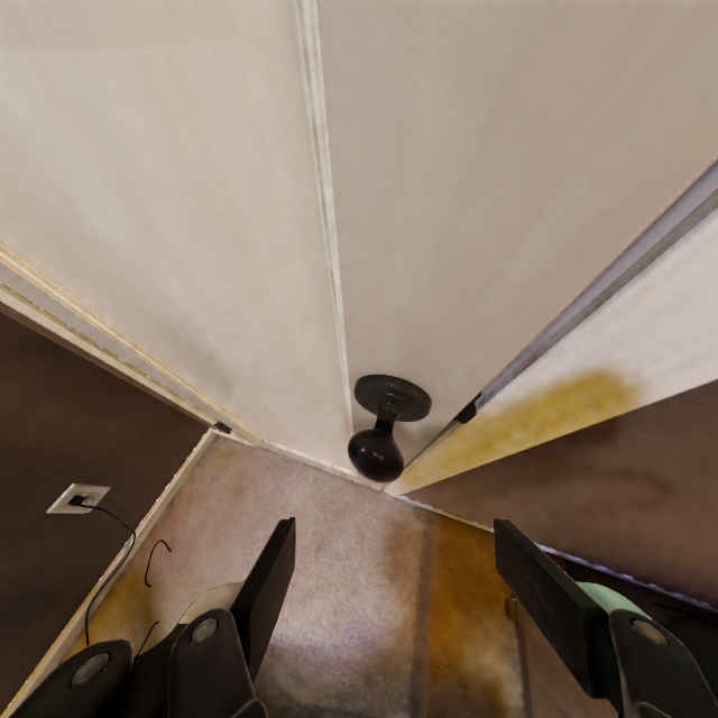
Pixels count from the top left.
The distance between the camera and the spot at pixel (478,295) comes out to 3.6 inches.
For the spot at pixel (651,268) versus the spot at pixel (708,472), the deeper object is the spot at pixel (708,472).
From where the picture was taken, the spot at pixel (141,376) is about 18.9 inches away.
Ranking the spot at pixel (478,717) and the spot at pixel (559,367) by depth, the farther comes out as the spot at pixel (478,717).
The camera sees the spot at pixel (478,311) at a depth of 3.8 inches.
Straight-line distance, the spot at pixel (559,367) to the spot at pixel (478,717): 44.5 inches.
